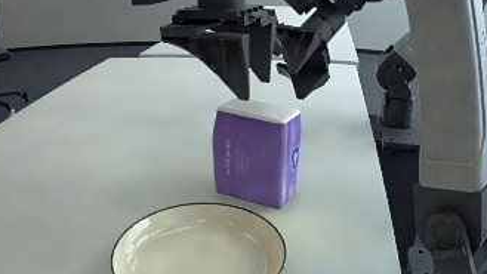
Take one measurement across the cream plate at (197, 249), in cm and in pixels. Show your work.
Actual size ≈ 18.0 cm
Opposite edges: (111, 262), (285, 262)
Apparent size = 285 - 111 = 174 px
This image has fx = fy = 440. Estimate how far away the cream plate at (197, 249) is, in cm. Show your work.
Distance = focal length × actual size / apparent size = 440 × 18.0 / 174 = 45.5 cm
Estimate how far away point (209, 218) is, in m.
0.521
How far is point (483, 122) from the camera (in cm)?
30.8
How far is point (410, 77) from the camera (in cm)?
74.9
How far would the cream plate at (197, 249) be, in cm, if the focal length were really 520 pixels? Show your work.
Distance = focal length × actual size / apparent size = 520 × 18.0 / 174 = 53.8 cm
